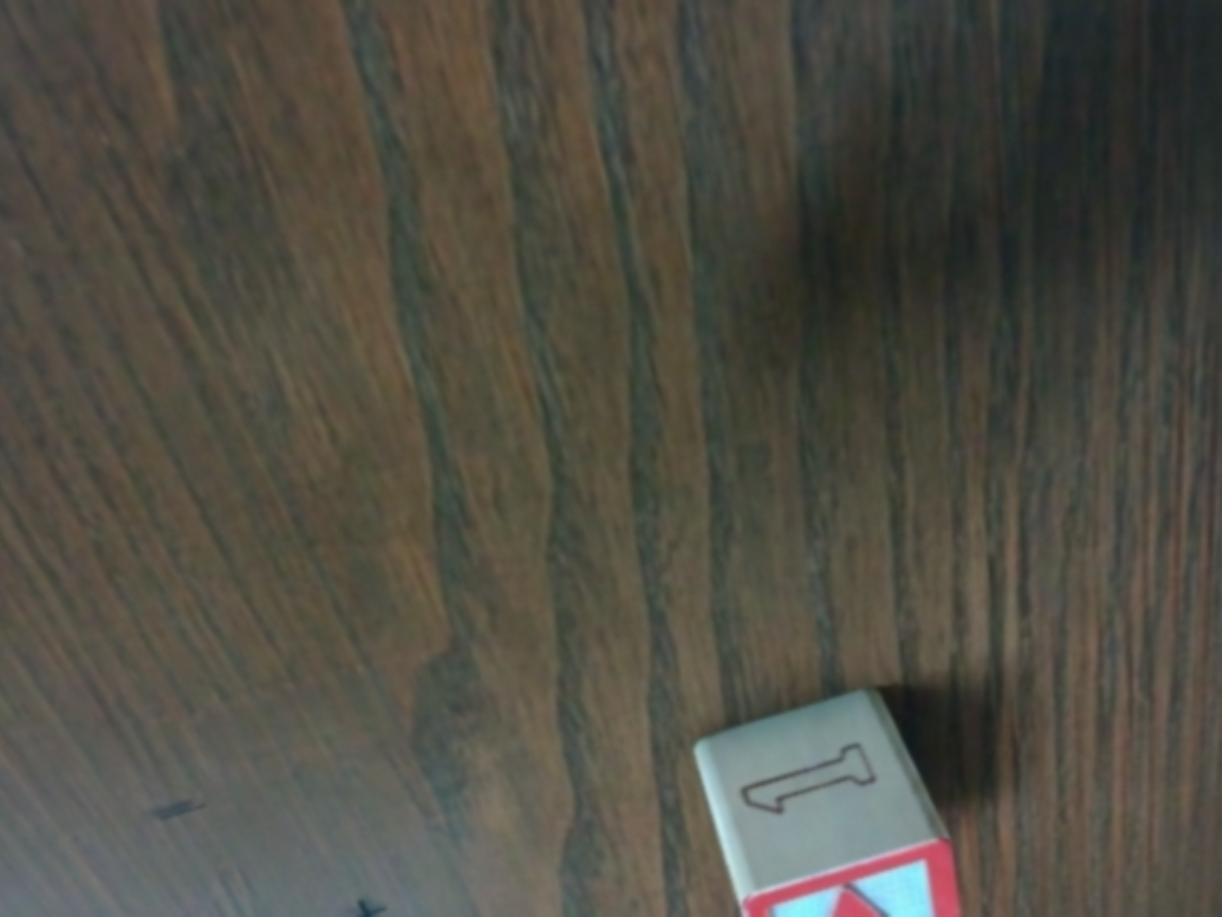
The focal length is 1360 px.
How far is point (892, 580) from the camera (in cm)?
19.7
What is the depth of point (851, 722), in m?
0.204
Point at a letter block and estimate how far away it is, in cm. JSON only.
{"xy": [847, 824], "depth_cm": 19.0}
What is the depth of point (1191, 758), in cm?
23.3
